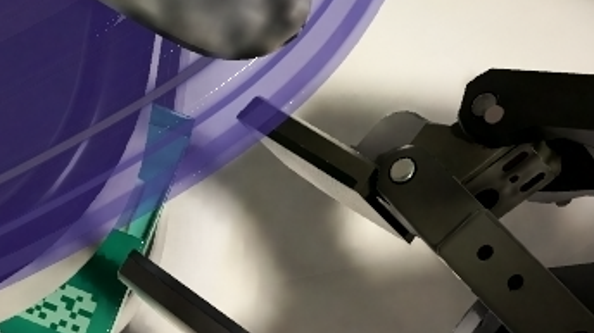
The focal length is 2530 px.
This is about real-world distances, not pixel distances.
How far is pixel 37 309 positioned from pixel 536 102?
0.407 ft

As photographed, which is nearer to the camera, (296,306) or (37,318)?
(37,318)

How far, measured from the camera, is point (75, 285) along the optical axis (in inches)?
20.40

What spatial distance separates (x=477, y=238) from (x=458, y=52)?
15.2 cm

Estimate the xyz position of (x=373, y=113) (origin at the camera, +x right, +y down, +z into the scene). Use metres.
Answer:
(0.018, -0.012, 0.582)

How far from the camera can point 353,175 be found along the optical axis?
466 mm

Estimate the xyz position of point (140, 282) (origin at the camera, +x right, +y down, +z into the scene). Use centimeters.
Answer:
(-3.0, 2.2, 47.8)

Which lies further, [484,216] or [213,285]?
[213,285]

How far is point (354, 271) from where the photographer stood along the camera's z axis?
1.894 ft

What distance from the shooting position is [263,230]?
578mm

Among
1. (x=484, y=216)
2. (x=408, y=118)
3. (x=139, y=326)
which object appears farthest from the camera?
(x=139, y=326)

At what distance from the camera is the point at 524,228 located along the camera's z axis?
1.901 feet

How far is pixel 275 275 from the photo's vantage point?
57.7 centimetres

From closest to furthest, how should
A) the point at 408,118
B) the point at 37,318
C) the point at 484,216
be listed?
the point at 484,216 → the point at 408,118 → the point at 37,318

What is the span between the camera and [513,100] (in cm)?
45.2

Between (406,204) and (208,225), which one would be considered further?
(208,225)

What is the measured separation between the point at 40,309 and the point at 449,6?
13.0cm

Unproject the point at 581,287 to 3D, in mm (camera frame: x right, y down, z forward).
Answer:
(48, 21, 432)

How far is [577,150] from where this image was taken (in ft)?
1.538

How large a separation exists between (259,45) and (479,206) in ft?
0.458

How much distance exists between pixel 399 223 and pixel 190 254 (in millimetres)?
112

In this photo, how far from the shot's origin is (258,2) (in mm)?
314
